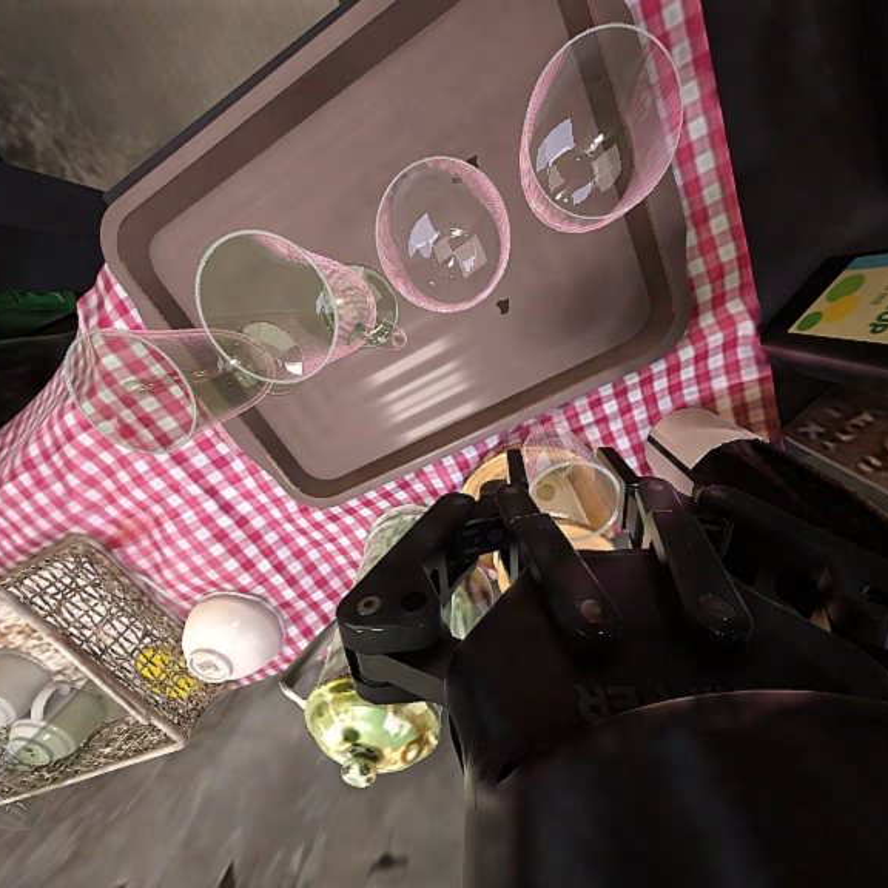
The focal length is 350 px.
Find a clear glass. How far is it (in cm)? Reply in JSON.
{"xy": [435, 230], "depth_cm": 27.3}
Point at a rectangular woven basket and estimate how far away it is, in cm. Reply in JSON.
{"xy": [57, 608], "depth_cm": 34.4}
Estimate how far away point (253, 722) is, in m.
0.411
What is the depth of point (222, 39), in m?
0.785
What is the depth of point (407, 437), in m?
0.353
